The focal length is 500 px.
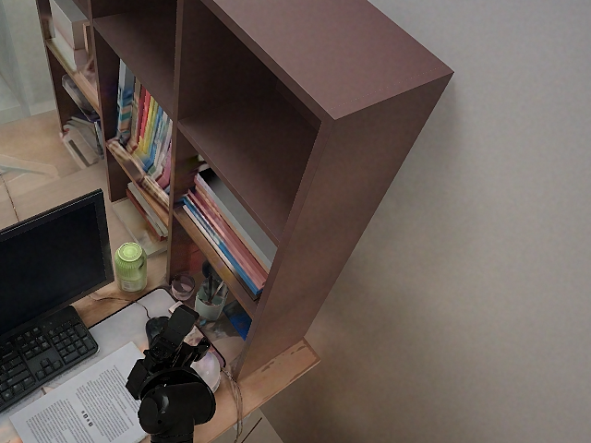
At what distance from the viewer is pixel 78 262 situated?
1.154 meters

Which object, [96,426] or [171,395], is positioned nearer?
[171,395]

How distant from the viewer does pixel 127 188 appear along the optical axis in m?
1.498

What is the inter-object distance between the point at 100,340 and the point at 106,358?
0.190ft

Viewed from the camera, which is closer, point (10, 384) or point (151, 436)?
point (151, 436)

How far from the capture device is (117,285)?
4.459 feet

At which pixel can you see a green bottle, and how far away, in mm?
[128, 282], 1310 mm

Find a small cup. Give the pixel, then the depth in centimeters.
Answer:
[184,282], 140.3 centimeters

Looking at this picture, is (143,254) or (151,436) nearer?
(151,436)

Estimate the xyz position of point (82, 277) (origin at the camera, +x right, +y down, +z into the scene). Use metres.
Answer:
(-0.513, 0.135, 1.205)

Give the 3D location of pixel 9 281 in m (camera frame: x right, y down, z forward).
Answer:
(-0.594, 0.126, 1.039)

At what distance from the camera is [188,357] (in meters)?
1.056

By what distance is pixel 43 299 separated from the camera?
116.1cm

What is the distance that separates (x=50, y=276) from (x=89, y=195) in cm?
23.6

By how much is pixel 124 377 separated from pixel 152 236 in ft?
1.363

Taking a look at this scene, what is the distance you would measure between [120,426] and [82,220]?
487 mm

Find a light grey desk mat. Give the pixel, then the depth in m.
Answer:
(114, 324), 1.300 m

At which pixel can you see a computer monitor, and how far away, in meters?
(36, 250), 1.027 meters

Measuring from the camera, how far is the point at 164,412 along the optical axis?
2.763ft

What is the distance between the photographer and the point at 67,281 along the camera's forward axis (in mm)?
1175

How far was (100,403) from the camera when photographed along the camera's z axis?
1170 mm
